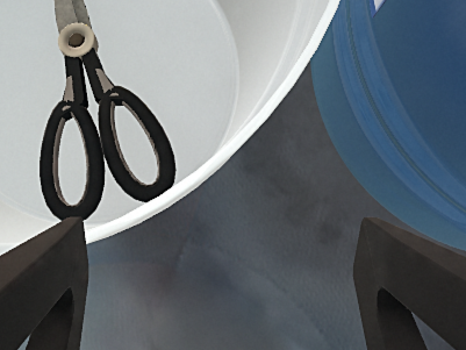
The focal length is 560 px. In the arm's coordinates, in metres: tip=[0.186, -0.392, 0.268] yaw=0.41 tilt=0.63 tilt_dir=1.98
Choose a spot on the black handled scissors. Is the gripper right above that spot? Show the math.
Black handled scissors: at (71, 15)
Where the gripper would land: (201, 242)
Gap right in the image ≈ -0.088 m
Gap up in the image ≈ 0.152 m
Image right, in the arm's axes = (cos(yaw), sin(yaw)) = (cos(0.41), sin(0.41)) = (0.917, 0.399)
Image up, in the arm's axes = (-sin(yaw), cos(yaw)) = (-0.399, 0.917)
Move = gap right × image right + gap up × image up = -0.088 × (0.917, 0.399) + 0.152 × (-0.399, 0.917) = (-0.141, 0.104) m
New position = tip + move = (0.186, -0.392) + (-0.141, 0.104) = (0.045, -0.288) m
Distance to move = √((-0.141)² + 0.104²) = 0.175 m
Lined up (within 0.02 m)? 0.175 ≥ 0.02, so no
